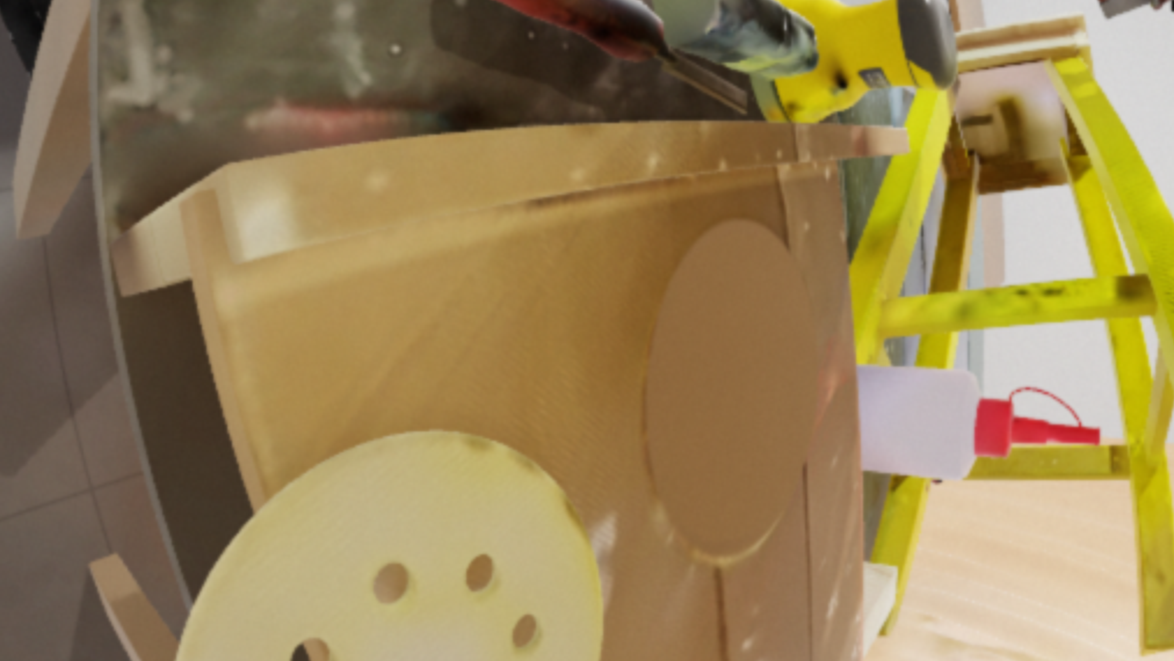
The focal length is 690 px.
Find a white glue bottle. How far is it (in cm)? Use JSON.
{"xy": [926, 409], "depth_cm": 33.1}
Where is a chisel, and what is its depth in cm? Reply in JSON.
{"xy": [597, 19], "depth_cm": 30.5}
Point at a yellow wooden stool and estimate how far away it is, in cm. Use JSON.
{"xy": [1010, 91], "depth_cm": 81.8}
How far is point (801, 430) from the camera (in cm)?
28.9
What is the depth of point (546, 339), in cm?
16.7
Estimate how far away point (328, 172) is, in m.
0.111
